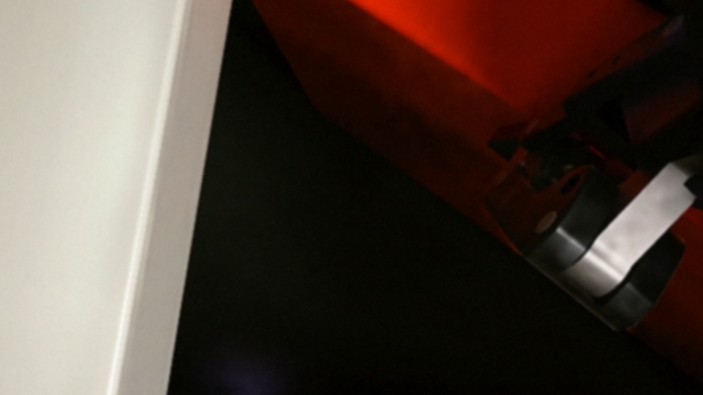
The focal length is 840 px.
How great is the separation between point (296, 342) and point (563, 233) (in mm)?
312

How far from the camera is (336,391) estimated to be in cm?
45.6

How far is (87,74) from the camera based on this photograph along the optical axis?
6.55 inches

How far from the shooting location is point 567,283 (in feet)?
0.57

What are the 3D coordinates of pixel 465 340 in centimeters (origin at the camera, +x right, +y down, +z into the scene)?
(6.0, 7.6, 45.3)

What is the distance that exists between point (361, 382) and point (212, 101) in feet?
0.97

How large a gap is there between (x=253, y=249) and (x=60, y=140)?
318 mm

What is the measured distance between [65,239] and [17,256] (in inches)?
0.41

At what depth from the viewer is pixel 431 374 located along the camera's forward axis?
452 millimetres

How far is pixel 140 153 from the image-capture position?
161 millimetres

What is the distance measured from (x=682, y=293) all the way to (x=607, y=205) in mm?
146

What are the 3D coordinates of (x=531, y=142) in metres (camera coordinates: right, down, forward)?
(0.047, -0.015, 0.226)

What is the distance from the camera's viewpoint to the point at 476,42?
25.2 centimetres

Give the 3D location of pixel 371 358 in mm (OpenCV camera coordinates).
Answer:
(11, 87, 458)

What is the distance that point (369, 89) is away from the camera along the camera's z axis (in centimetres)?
34.9

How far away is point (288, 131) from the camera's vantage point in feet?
1.61

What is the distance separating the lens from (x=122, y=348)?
0.506 feet

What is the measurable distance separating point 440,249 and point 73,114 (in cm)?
32.1
